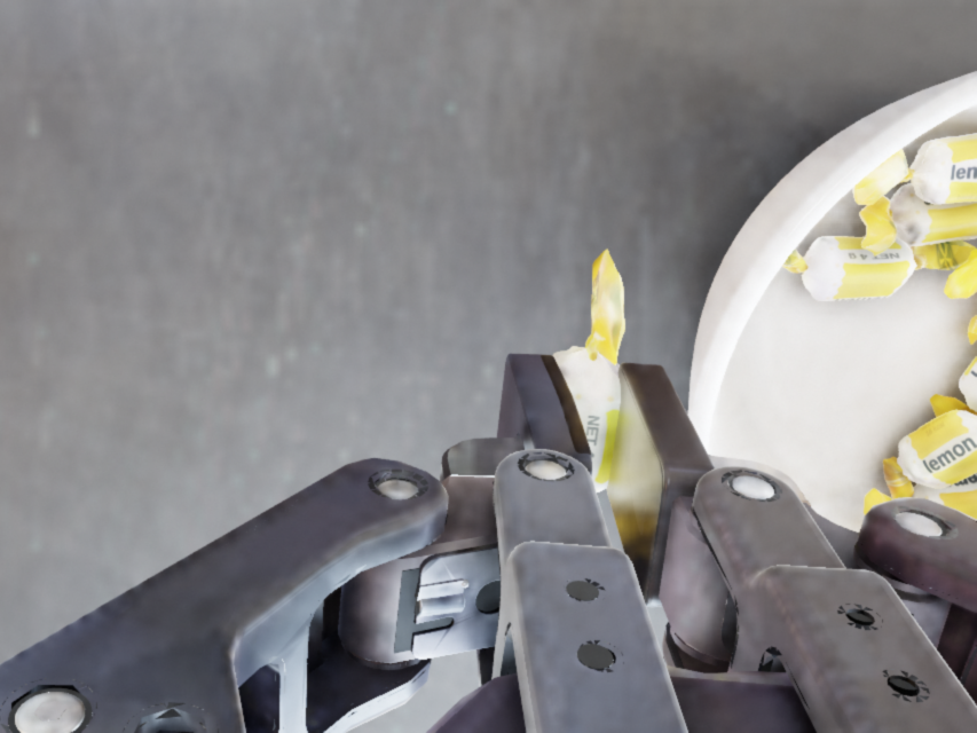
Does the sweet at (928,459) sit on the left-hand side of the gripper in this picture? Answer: no
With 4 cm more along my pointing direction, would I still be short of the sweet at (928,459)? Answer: yes
